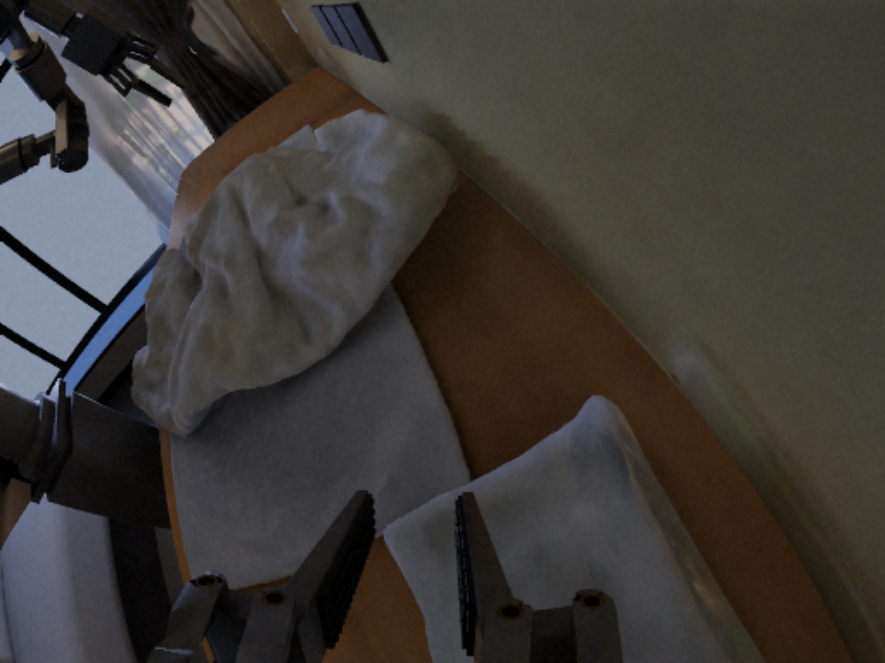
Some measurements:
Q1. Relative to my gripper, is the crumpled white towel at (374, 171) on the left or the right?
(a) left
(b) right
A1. (a)

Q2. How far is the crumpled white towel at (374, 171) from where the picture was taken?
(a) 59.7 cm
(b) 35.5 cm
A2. (b)

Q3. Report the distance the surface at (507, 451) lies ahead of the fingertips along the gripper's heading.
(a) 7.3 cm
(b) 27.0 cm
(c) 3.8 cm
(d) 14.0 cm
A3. (d)

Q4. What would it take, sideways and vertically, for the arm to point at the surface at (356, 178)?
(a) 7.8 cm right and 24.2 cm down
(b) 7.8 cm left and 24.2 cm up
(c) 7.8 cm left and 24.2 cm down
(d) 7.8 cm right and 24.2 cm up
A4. (b)

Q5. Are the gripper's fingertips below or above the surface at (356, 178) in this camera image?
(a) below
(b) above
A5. (a)

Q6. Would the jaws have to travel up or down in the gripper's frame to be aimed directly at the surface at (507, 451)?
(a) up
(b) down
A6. (b)

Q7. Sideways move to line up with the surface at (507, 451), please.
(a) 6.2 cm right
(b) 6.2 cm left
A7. (a)

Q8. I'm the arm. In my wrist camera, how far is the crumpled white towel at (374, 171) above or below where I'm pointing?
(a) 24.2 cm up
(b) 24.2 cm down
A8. (a)

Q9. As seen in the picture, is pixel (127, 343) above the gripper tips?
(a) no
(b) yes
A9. (b)

